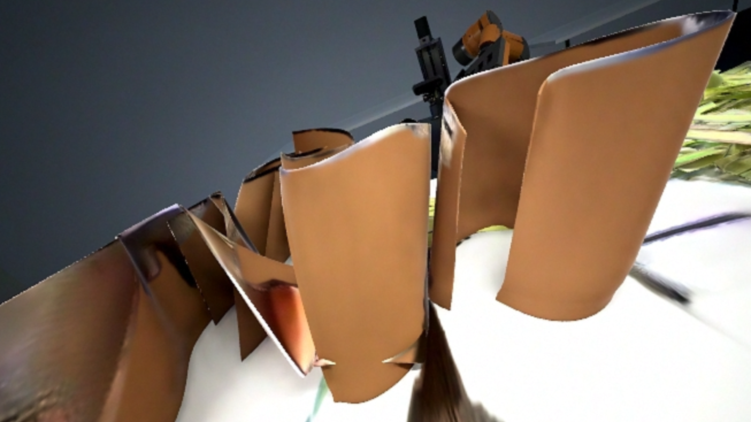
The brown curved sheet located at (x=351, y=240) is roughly 22.8cm across.
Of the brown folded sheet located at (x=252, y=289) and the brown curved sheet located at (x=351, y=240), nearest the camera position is the brown curved sheet.
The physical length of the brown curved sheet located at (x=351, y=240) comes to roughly 38.2cm.
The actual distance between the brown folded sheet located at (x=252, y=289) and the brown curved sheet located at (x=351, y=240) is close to 27.7cm.
